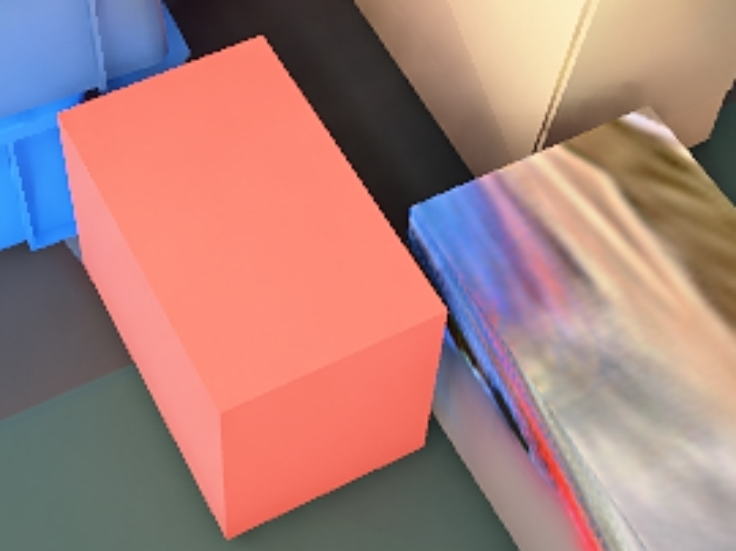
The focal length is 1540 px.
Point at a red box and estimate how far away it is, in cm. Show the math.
Position in the image: (282, 260)
Edges: (156, 76), (362, 475)
Size in pixels = sqrt((362 - 156)**2 + (475 - 76)**2) = 449 px
Actual size ~ 15.8 cm
Distance from the camera = focal length * actual size / size in pixels = 1540 * 15.8 / 449 = 54.2 cm
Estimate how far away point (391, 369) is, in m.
0.499
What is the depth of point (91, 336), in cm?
59.2
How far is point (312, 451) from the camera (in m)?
0.519
